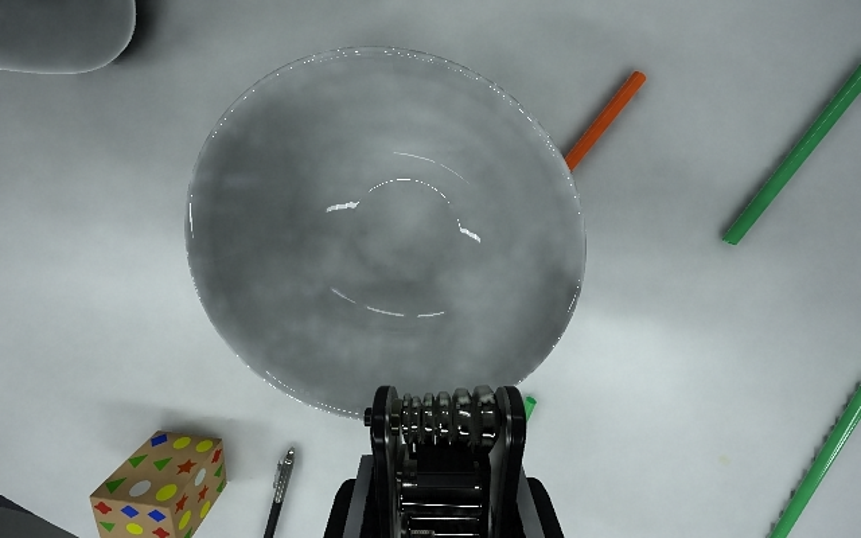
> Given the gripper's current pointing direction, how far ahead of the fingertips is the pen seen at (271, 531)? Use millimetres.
106 millimetres
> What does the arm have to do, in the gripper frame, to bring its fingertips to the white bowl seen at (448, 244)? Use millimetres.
7 millimetres to the right; 59 millimetres up; 102 millimetres forward
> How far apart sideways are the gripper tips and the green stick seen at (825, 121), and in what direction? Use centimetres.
21.0 centimetres to the right
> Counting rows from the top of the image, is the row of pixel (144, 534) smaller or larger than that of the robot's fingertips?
larger
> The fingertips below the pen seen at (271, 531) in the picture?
no
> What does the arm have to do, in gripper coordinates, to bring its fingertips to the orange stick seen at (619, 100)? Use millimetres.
97 millimetres to the right; 138 millimetres up; 99 millimetres forward
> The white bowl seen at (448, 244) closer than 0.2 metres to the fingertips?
yes
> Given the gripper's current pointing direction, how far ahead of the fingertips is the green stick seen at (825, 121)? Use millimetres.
99 millimetres
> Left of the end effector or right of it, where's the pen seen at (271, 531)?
left
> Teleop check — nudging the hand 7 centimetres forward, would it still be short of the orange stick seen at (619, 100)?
yes
